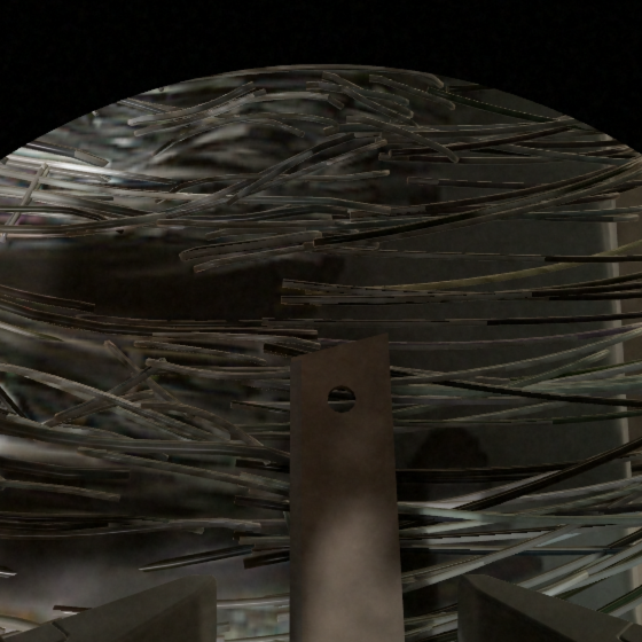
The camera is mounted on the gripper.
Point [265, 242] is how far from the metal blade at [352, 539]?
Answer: Around 65mm, point to point.
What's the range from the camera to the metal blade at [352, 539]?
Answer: 124mm from the camera.
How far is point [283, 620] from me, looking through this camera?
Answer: It's roughly 134mm from the lens.
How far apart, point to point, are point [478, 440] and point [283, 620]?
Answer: That's roughly 54mm.
